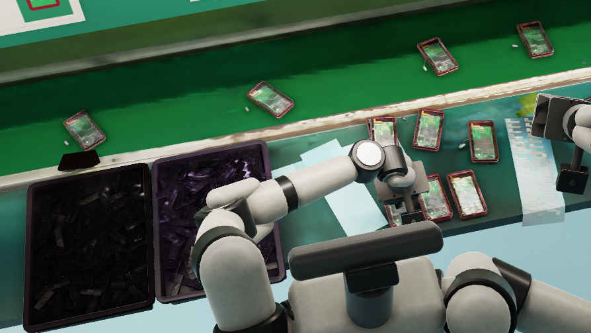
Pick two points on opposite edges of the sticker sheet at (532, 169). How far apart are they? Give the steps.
Real size: about 8.8 cm
Opposite edges: (515, 173), (555, 166)
Apparent size = sqrt((555 - 515)^2 + (173 - 166)^2) = 41 px
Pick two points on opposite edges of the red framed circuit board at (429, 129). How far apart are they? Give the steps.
Real size: about 5.7 cm
Opposite edges: (415, 128), (441, 131)
Apparent size = sqrt((441 - 415)^2 + (131 - 128)^2) = 26 px
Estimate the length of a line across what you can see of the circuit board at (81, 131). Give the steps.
Real size: about 6.0 cm
Opposite edges: (74, 138), (94, 122)
Apparent size = sqrt((94 - 74)^2 + (138 - 122)^2) = 26 px
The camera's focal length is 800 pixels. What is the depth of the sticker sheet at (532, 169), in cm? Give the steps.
Depth = focal length * real size / apparent size = 800 * 8.8 / 41 = 171.7 cm
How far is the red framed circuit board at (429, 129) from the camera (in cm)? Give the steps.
Depth = focal length * real size / apparent size = 800 * 5.7 / 26 = 175.4 cm
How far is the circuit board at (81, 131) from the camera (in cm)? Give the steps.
Depth = focal length * real size / apparent size = 800 * 6.0 / 26 = 184.6 cm
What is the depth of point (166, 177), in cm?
170.2
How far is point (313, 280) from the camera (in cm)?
103.7
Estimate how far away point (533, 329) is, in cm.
113.2
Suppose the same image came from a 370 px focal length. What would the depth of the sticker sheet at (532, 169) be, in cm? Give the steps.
Depth = focal length * real size / apparent size = 370 * 8.8 / 41 = 79.4 cm
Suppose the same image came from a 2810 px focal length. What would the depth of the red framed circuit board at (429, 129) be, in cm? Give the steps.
Depth = focal length * real size / apparent size = 2810 * 5.7 / 26 = 616.0 cm
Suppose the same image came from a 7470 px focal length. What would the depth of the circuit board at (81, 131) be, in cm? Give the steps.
Depth = focal length * real size / apparent size = 7470 * 6.0 / 26 = 1723.8 cm
